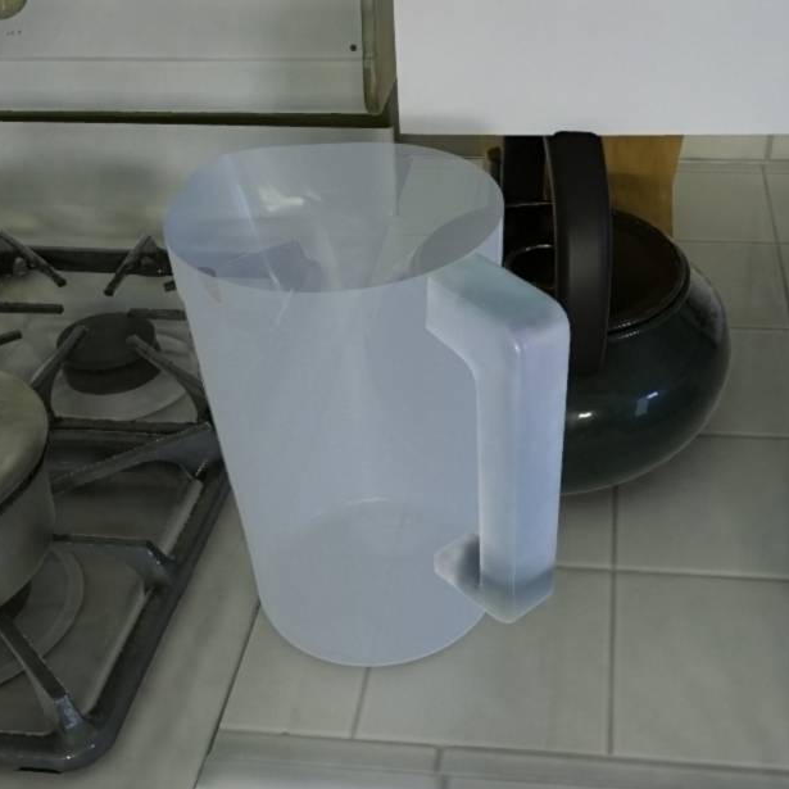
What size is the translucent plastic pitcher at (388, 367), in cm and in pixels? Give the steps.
Real size ≈ 22.6 cm
Endpoints: (329, 143), (461, 637)
Size in pixels = sqrt((461 - 329)^2 + (637 - 143)^2) = 511 px
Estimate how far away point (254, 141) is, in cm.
82.5
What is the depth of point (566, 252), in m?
0.500
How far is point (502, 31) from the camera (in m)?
0.482
